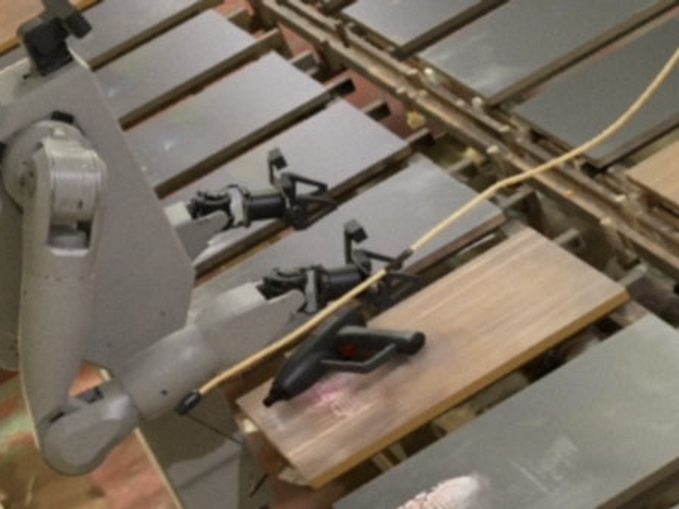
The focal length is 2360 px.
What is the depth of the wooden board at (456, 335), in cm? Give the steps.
True span: about 62.8 cm
Edge pixels: (274, 445), (581, 261)
Apparent span = sqrt((581 - 274)^2 + (445 - 261)^2) = 358 px
Depth = focal length * true span / apparent span = 2360 * 62.8 / 358 = 414.0 cm
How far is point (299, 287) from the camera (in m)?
3.93
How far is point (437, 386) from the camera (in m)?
3.96
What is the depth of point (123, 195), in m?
3.96
